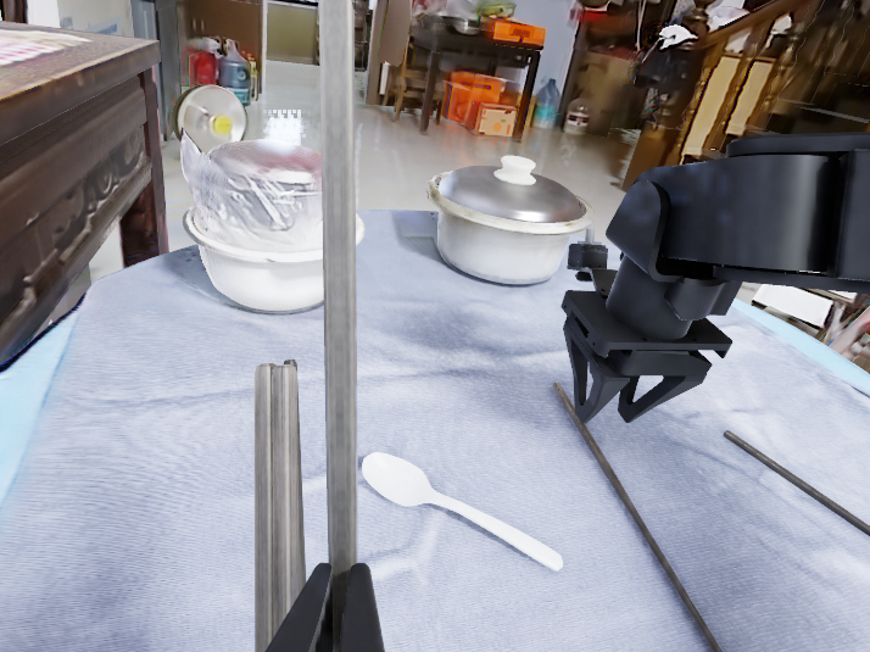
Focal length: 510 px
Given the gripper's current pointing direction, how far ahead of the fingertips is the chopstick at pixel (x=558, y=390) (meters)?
0.342 meters
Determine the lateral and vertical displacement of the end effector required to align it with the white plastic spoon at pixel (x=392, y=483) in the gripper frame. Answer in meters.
0.005 meters to the right, 0.176 meters down
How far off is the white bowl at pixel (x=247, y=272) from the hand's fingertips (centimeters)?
42.5 centimeters
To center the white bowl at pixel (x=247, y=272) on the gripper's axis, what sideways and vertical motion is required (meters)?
0.141 meters to the left, 0.076 meters down
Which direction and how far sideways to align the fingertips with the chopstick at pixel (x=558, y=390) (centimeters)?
16.2 centimeters to the right
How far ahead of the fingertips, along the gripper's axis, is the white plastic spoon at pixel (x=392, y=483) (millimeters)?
221 millimeters
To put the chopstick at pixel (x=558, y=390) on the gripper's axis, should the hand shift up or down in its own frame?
down
